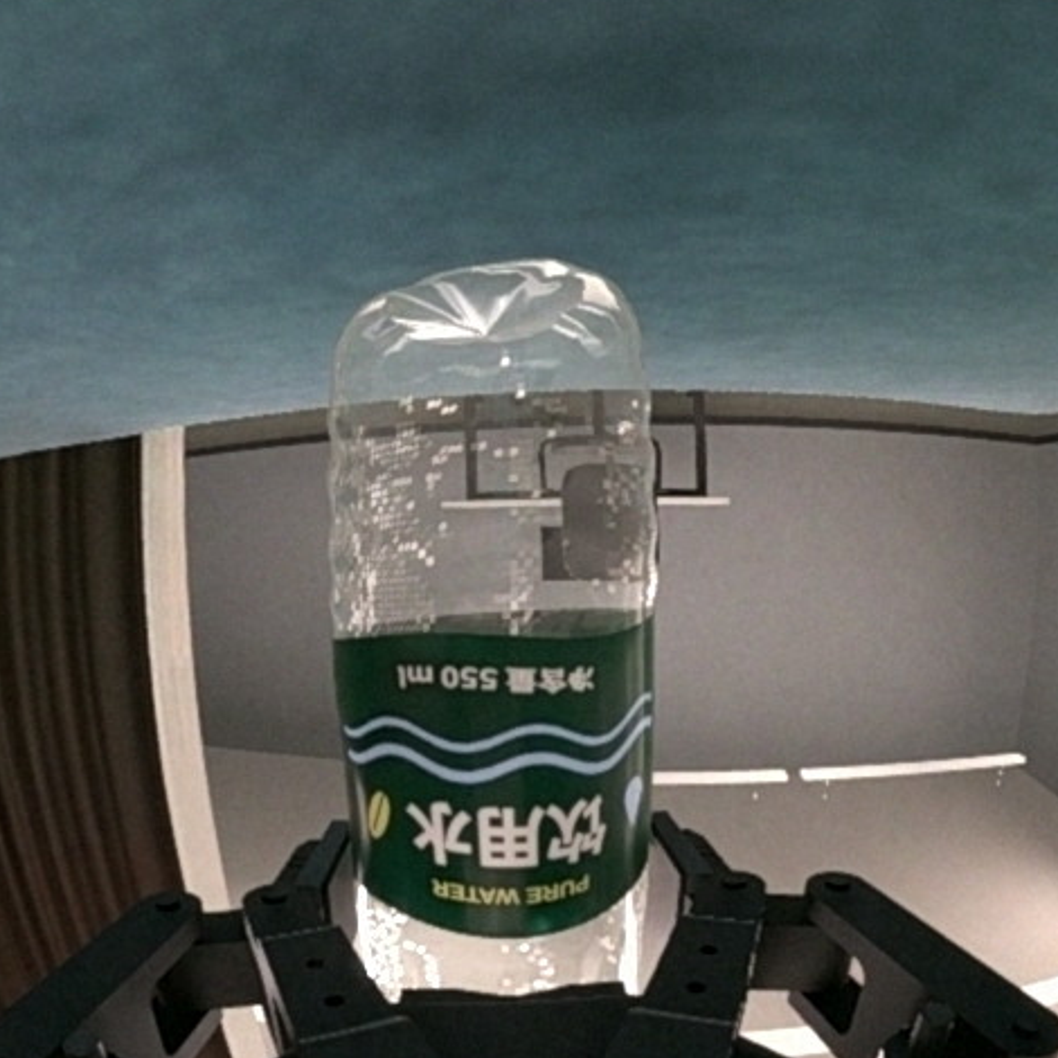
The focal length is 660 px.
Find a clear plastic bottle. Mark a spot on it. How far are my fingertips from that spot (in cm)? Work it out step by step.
Where the fingertips would meet: pixel (500, 858), depth ≈ 14.6 cm
Clear plastic bottle: pixel (536, 836), depth ≈ 10.4 cm
Forward = object depth - fingertip depth = 10.4 - 14.6 = -4.2 cm
Right of the fingertips ≈ 0.3 cm
Down from the fingertips ≈ -2.0 cm
Total distance = √(forward² + right² + down²) = √((-4.2)² + 0.3² + (-2.0)²) = 4.7 cm
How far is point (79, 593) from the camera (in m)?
0.397
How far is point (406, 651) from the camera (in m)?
0.104
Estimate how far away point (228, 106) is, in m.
0.066
